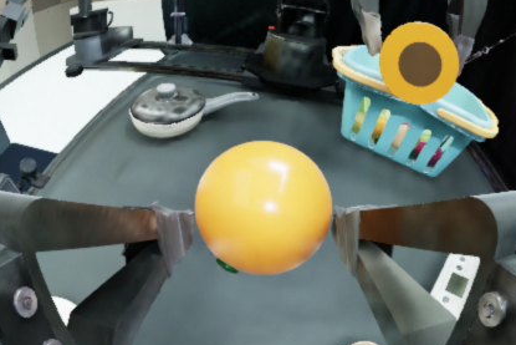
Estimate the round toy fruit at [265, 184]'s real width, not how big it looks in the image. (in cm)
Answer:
5.1 centimetres
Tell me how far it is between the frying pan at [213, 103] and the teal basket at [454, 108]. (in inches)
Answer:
13.3 inches
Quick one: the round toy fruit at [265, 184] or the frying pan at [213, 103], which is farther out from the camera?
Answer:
the frying pan
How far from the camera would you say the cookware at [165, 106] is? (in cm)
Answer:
32.7 centimetres
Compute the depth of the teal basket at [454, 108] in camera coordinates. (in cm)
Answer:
26.1 centimetres
